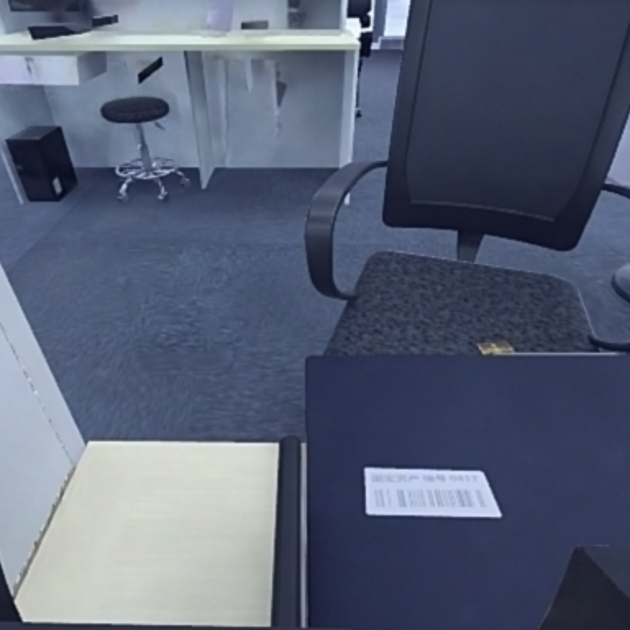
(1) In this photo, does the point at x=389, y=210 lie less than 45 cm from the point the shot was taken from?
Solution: No
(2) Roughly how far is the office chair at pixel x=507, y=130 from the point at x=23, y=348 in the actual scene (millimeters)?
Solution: 953 mm
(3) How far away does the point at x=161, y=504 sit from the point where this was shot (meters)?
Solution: 0.252 m
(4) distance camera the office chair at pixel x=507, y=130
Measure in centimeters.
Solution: 90.7 cm
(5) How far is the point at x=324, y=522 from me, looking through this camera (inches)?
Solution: 8.7 in
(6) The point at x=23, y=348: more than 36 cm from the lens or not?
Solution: No
